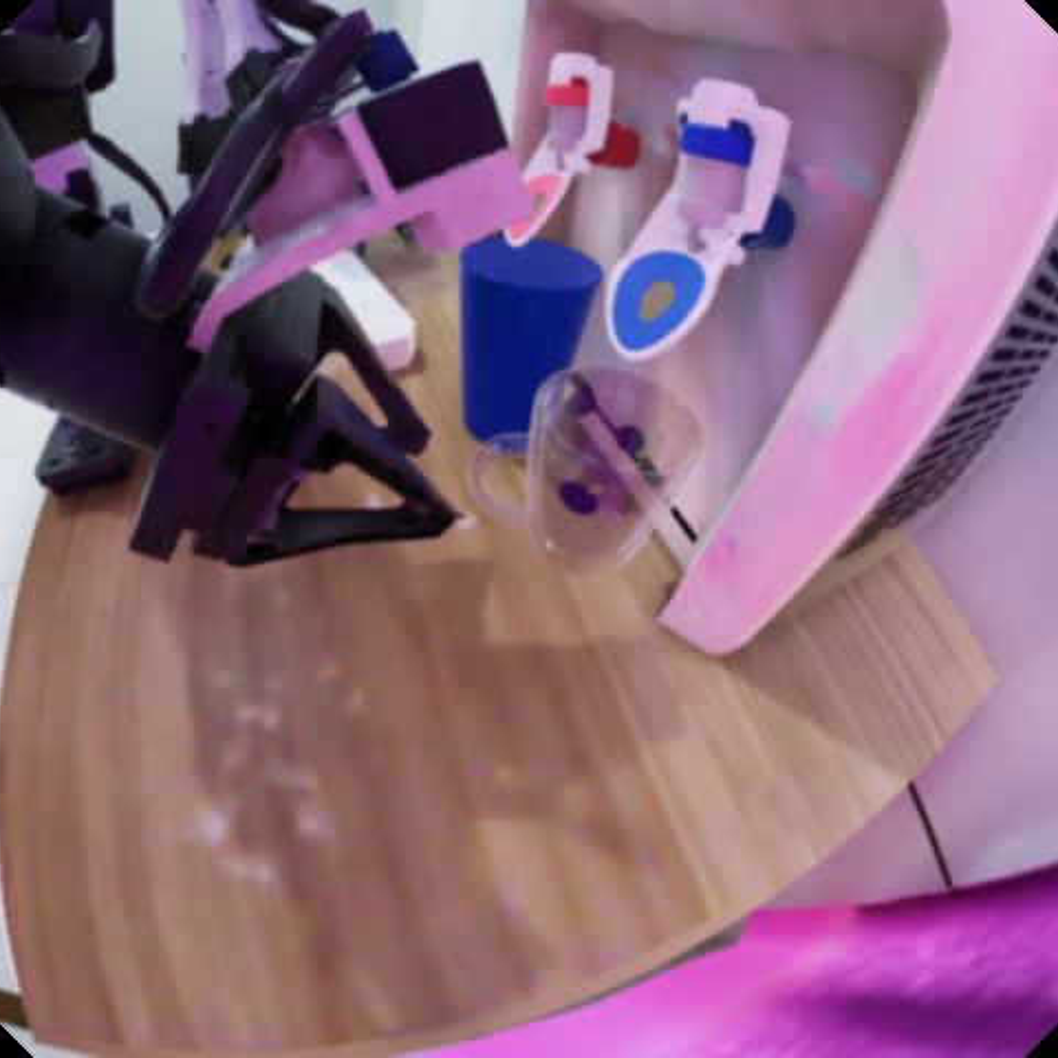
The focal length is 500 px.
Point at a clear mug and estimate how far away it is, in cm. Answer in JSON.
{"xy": [598, 444], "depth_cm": 25.4}
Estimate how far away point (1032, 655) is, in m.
0.21
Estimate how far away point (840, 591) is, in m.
0.27
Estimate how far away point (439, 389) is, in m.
0.33
